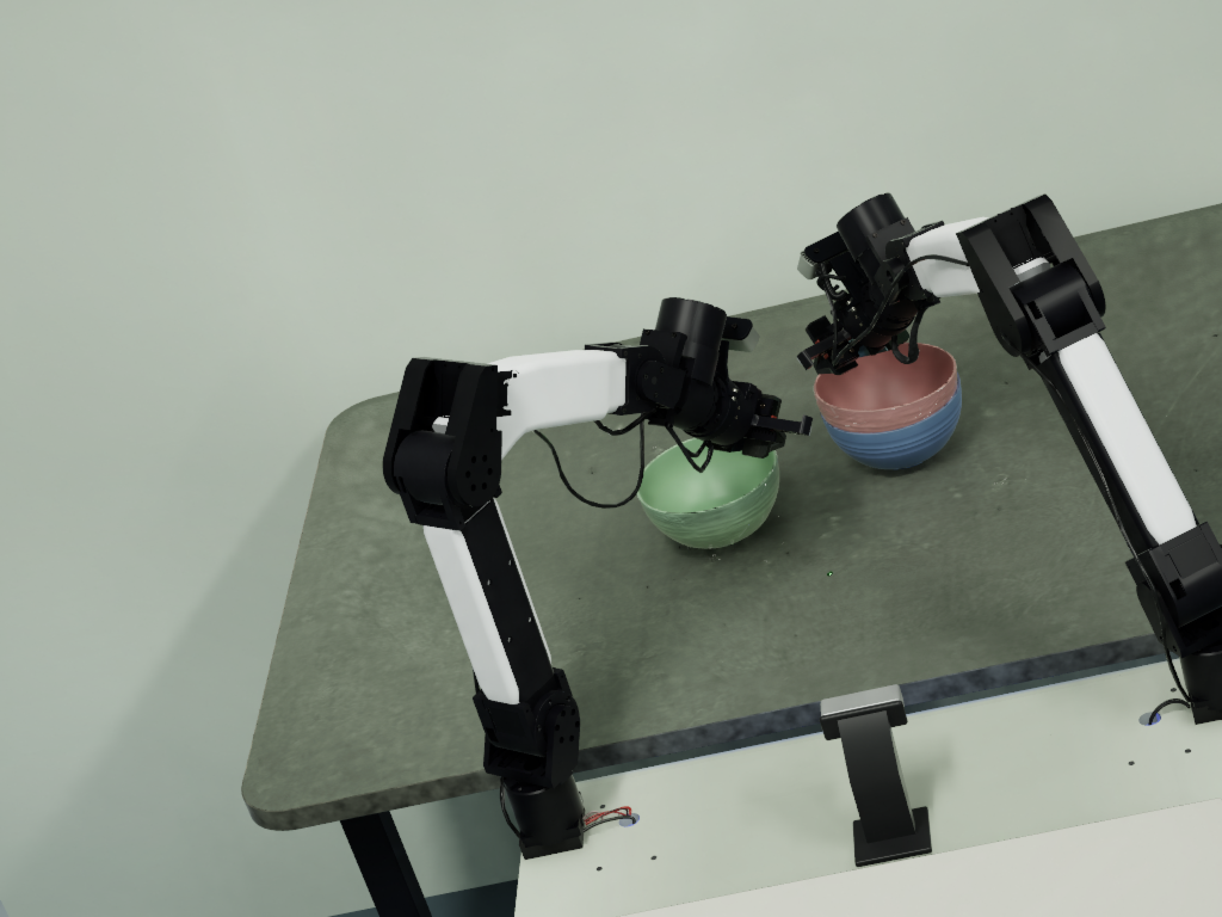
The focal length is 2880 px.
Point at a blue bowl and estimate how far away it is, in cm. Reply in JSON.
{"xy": [939, 428], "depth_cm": 288.9}
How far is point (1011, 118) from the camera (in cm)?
318.5
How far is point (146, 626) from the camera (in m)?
3.58
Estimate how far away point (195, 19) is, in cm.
315.3
